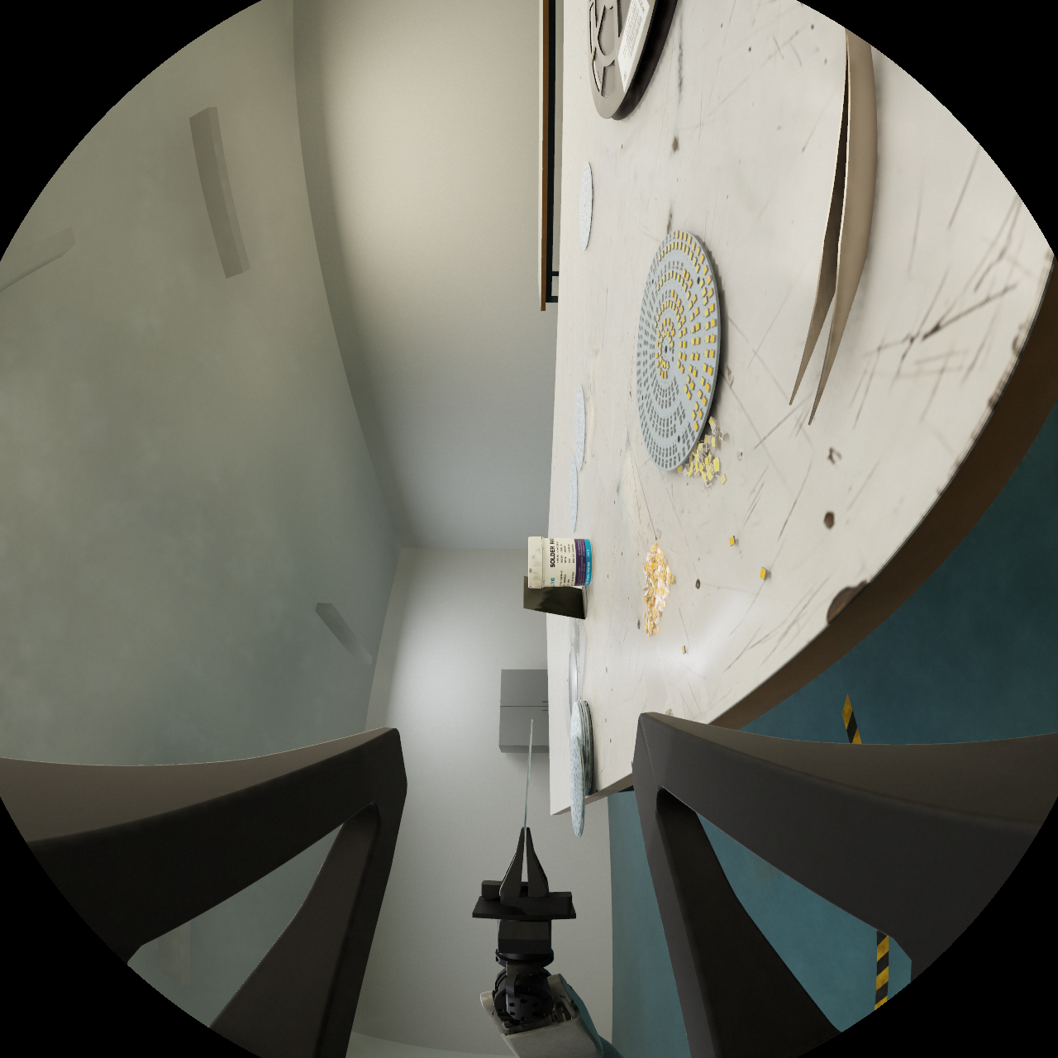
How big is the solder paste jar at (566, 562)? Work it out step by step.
Real size ≈ 5.9 cm
Edge pixels: (542, 562), (593, 562)
Size in pixels = 593 - 542 = 51 px
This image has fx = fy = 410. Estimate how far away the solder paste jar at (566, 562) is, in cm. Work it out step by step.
Depth = focal length * real size / size in pixels = 410 * 5.9 / 51 = 47.4 cm
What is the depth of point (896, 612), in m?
0.681
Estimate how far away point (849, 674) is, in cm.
82.6
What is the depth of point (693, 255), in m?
0.139
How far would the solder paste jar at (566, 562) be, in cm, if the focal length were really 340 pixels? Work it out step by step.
Depth = focal length * real size / size in pixels = 340 * 5.9 / 51 = 39.3 cm
